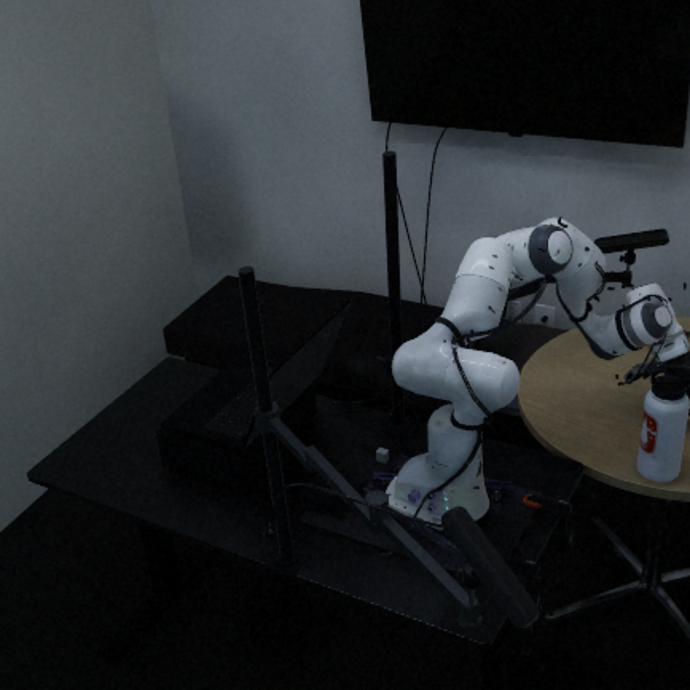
Which one's further back, the black desk located at (303, 493) or the spot at (440, 282)?
Answer:
spot at (440, 282)
What is the Euclidean distance between the spot at (112, 490) and the black desk located at (303, 493), in centimeters? Roughly is fine. Leave out the unit.
Answer:
48
Which is nearer in depth, the spot at (270, 250) or the white bottle located at (657, 419)?
Answer:
white bottle located at (657, 419)
Tell me the distance between the camera and the spot at (521, 163). (in centimeters) Roughly is fine. Leave out the unit.
Answer:
316
Which one's further back, the spot at (365, 45) or the spot at (112, 490)?
Answer:
spot at (365, 45)
Check: the spot at (388, 83) nearer than 240 cm to camera? Yes or no?
Answer:
no
